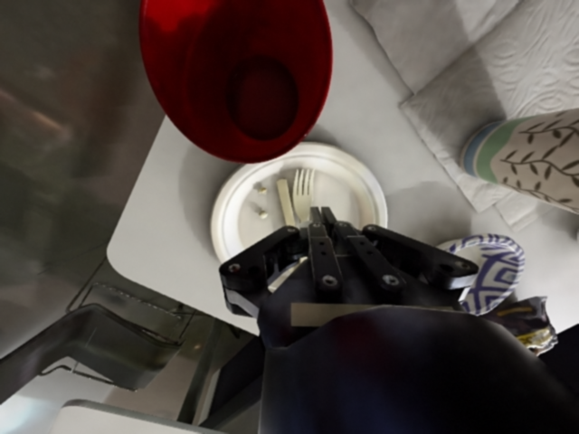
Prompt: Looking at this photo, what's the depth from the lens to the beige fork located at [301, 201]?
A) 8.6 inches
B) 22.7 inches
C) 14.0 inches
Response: A

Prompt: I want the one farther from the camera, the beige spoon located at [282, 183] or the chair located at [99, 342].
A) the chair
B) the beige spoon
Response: A

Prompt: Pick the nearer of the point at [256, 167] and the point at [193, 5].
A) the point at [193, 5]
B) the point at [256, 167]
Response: A

